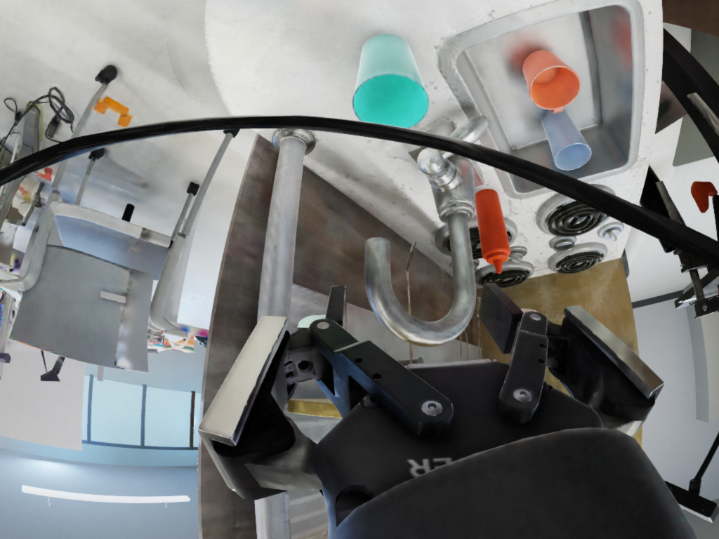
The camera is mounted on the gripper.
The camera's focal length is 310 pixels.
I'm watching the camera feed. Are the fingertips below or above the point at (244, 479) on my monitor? above
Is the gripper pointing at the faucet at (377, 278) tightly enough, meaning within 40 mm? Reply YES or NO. YES
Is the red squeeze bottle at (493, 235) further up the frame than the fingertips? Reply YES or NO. YES
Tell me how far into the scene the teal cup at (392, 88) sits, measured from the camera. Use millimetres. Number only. 206
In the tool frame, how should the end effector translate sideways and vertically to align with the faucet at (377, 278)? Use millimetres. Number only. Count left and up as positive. 17, -13
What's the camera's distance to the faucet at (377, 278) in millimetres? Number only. 218
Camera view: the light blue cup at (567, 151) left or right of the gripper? right
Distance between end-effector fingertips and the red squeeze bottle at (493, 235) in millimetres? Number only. 207
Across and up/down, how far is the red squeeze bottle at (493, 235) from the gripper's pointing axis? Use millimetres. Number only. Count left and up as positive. -122, -13
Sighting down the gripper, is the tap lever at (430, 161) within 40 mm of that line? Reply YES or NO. NO
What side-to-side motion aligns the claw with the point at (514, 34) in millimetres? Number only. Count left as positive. -119
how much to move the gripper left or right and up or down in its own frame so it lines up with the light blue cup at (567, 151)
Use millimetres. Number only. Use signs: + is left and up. -226, 94
